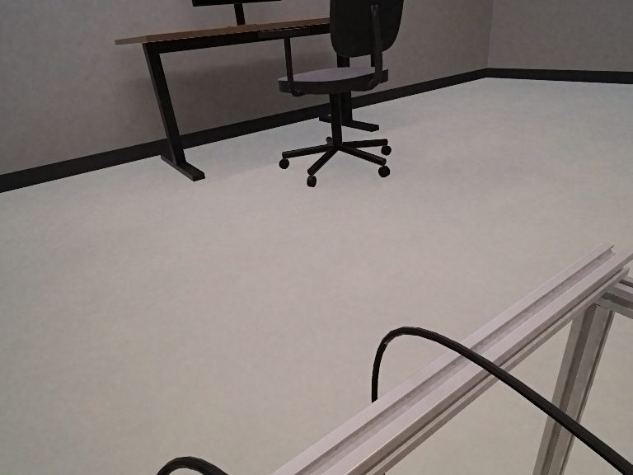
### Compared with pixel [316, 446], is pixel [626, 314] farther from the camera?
yes

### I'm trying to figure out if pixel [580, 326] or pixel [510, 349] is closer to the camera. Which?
pixel [510, 349]

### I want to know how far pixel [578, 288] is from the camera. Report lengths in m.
0.250

